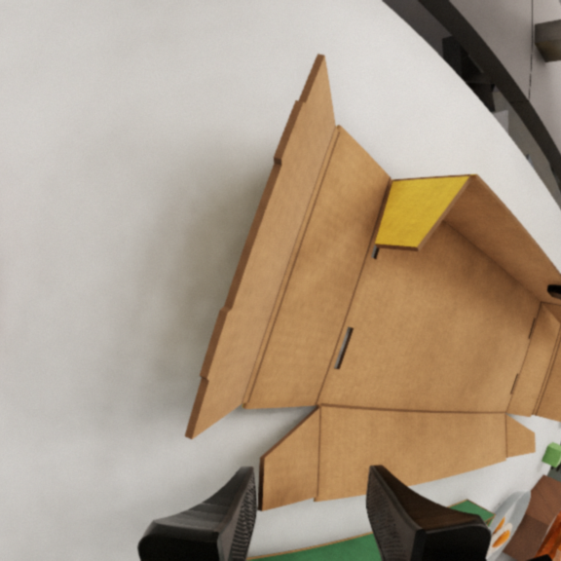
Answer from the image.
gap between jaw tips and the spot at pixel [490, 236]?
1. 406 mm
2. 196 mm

2

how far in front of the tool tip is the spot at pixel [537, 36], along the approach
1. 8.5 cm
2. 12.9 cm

2

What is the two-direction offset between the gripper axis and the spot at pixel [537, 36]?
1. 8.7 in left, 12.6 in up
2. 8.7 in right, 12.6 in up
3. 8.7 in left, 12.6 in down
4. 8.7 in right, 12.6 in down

2

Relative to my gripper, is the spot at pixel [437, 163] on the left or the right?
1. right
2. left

1

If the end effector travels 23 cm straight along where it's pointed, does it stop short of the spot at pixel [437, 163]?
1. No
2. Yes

1

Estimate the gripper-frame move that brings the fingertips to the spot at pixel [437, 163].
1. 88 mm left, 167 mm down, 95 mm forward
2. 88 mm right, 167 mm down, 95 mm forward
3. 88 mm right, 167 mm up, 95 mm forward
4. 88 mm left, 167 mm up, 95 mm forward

3

